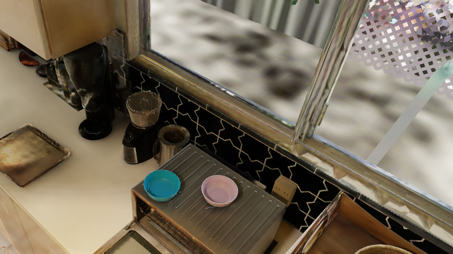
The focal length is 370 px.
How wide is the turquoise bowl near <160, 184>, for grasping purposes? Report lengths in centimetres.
About 11cm.
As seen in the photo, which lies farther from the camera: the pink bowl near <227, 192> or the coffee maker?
The coffee maker.
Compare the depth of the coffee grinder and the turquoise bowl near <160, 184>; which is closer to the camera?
The turquoise bowl.
